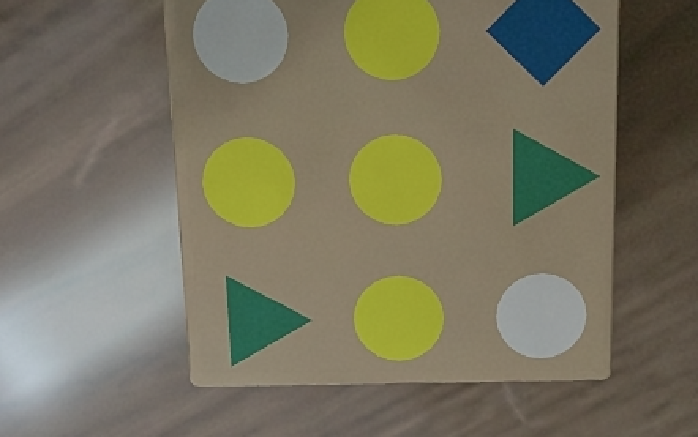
[request] Is the beige patterned cube at (338, 202) nearer than 4 inches to the camera or not? Answer yes or no.
[reply] no
[request] How far is the surface at (149, 341) from where the picture was taken? A rough figure will do.
[reply] 10 inches
[request] From the camera, how far is the surface at (394, 79)? A rough figure will do.
[reply] 7 inches
[request] Compared with the surface at (577, 232), is the surface at (142, 24) farther from the camera? Answer yes or no.
[reply] yes
[request] What's the z-distance of the surface at (123, 141) from the camera? A rough figure will do.
[reply] 9 inches
[request] Who's farther from the camera here, the surface at (420, 18) or the surface at (155, 298)?
[reply] the surface at (155, 298)
[request] how far between the beige patterned cube at (338, 202) and the surface at (149, 341)
A rough figure will do.
[reply] 3 inches
